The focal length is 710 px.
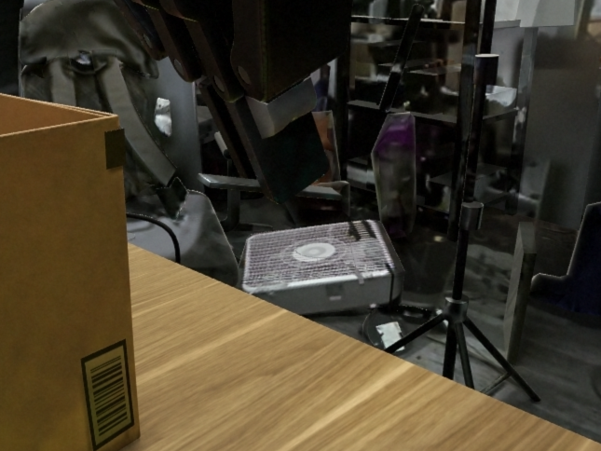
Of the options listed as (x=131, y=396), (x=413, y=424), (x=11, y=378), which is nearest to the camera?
(x=11, y=378)

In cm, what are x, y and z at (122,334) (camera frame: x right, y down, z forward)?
(-13.3, 8.1, 52.5)

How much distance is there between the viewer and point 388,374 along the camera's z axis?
2.167 feet

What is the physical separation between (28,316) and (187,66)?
0.307 meters

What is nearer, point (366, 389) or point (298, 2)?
point (298, 2)

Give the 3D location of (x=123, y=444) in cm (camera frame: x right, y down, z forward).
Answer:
(-13.9, 17.2, 55.2)

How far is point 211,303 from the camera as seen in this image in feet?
2.598

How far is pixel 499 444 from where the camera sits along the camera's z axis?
566 mm

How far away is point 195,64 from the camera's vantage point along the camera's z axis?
0.204 meters

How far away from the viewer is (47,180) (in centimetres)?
43.9

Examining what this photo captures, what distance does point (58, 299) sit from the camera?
0.469 metres

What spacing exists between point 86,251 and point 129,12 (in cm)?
29.0

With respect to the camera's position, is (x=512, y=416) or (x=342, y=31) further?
(x=512, y=416)

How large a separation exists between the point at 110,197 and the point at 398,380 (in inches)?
12.63

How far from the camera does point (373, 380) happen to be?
65.0cm

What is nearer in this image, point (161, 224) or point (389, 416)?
point (389, 416)

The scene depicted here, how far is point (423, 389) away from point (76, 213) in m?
0.348

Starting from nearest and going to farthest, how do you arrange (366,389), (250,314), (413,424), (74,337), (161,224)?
1. (74,337)
2. (413,424)
3. (366,389)
4. (250,314)
5. (161,224)

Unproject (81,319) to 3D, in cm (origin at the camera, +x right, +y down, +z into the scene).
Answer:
(-15.3, 6.5, 49.0)

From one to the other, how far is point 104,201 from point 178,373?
0.769 ft

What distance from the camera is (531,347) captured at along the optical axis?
81.46 inches

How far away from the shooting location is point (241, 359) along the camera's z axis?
0.681 m

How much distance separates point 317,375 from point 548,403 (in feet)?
4.397
